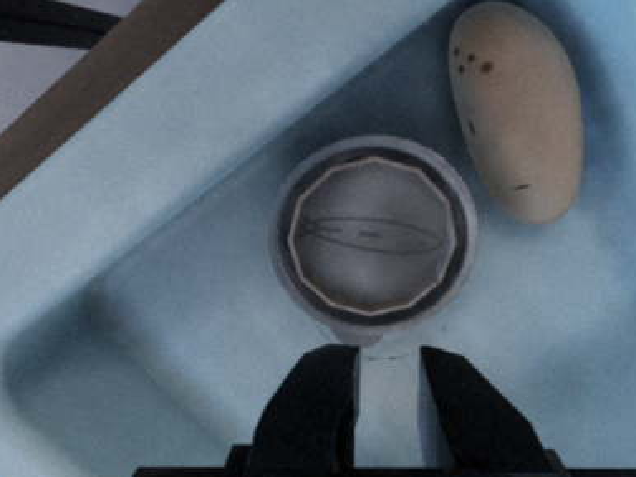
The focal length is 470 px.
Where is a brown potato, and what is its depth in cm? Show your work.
Position in the image: (517, 113)
Edge pixels: (493, 0), (548, 223)
Apparent size = √((548 − 493)² + (223 − 0)²) = 230 px
True size ≈ 6.9 cm
Distance = focal length × true size / apparent size = 470 × 6.9 / 230 = 14.1 cm
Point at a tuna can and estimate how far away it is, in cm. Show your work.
Position in the image: (448, 249)
Edge pixels: (314, 179), (428, 293)
Apparent size = √((428 − 314)² + (293 − 179)²) = 161 px
True size ≈ 5.3 cm
Distance = focal length × true size / apparent size = 470 × 5.3 / 161 = 15.5 cm
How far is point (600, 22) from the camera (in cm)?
12.3
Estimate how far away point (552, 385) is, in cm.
20.1
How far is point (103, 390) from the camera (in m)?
0.174
